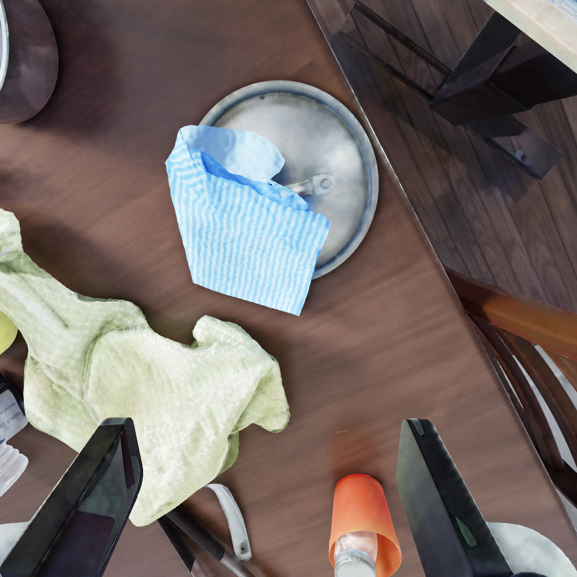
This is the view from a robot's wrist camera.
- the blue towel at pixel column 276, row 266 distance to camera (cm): 37
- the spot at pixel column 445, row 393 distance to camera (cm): 42
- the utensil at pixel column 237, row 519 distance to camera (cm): 51
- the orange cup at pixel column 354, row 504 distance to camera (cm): 42
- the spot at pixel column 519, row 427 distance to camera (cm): 43
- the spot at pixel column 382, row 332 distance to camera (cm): 41
